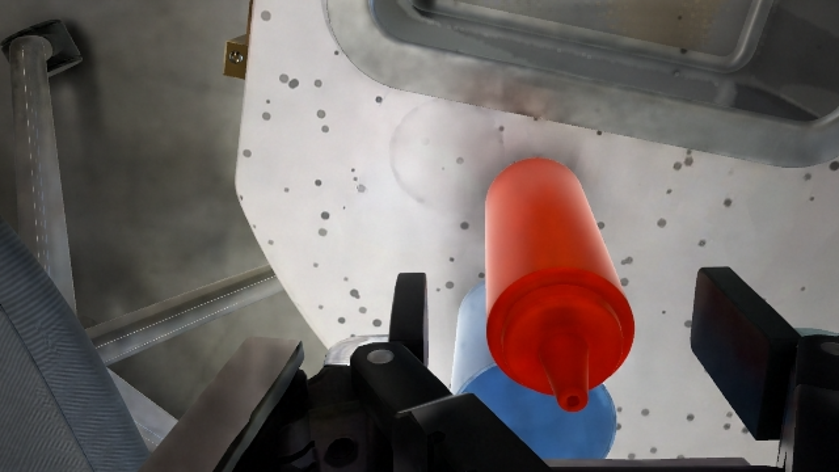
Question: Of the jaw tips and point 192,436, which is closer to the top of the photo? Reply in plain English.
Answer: The jaw tips are closer to the top edge than point 192,436.

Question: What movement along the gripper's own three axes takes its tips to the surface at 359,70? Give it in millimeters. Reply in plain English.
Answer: Estimate: 55 millimetres to the left, 41 millimetres up and 77 millimetres forward.

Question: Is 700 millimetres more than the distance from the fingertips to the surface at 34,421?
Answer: yes

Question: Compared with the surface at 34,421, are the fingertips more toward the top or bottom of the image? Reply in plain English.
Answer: The fingertips are nearer the top of the image than the surface at 34,421.

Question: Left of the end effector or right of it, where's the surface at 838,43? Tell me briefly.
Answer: Should be right.

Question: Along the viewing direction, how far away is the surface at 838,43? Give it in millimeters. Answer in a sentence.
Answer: The surface at 838,43 sits about 235 millimetres away.

